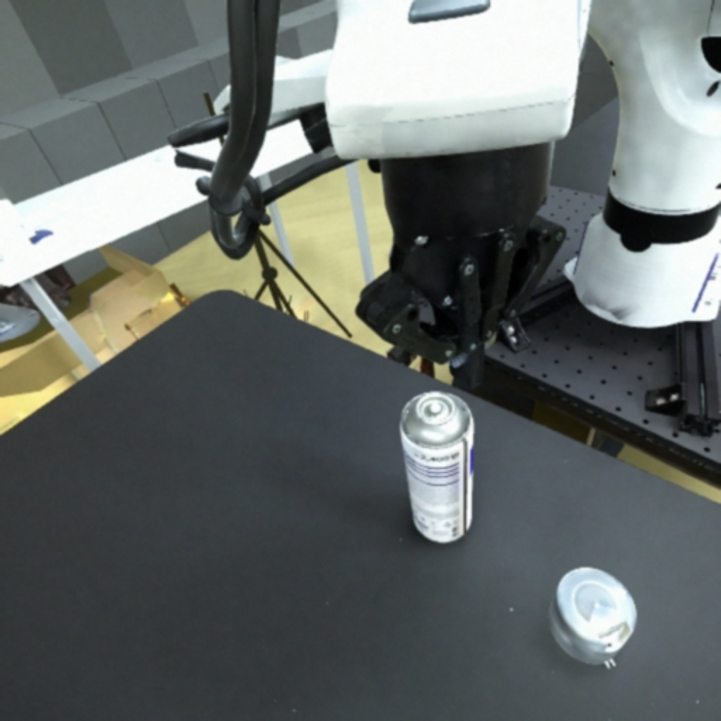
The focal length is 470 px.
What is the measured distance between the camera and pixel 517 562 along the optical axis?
1.506ft

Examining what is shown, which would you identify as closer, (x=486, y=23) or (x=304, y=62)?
(x=486, y=23)

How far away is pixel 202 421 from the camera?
654mm

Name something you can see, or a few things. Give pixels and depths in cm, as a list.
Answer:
- clear plastic lid (587,644): 36.8 cm

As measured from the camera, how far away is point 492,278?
0.244 meters

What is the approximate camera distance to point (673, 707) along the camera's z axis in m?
0.365

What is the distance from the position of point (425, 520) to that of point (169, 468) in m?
0.340

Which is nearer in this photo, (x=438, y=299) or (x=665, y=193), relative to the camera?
(x=438, y=299)

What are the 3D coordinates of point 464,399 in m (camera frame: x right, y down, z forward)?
(0.133, 0.050, 0.612)

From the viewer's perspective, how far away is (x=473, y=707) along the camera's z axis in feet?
1.260

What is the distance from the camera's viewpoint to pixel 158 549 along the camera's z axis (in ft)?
1.725

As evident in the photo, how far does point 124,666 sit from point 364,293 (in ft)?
1.836

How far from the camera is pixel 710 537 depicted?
0.449 meters

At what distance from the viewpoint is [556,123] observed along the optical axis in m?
0.117

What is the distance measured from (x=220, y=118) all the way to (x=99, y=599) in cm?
50.1

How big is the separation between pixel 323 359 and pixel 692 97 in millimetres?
507

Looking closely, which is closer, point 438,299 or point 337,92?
point 337,92

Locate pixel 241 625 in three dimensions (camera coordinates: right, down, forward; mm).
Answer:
(-114, 255, 456)
